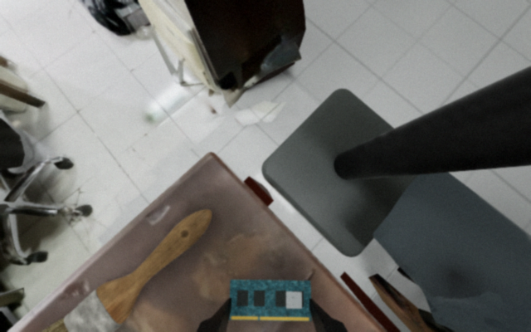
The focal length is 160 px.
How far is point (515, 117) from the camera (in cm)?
19.2
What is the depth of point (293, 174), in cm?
70.6
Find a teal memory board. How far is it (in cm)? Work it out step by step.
Pixel: (268, 297)
Endpoints: (231, 300), (309, 300)
Apparent size = 309 - 231 = 78 px
Actual size ≈ 6.4 cm
Depth = focal length × actual size / apparent size = 160 × 6.4 / 78 = 13.1 cm
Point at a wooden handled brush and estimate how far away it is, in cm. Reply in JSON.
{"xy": [91, 314], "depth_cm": 13.6}
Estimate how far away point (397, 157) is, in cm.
37.2
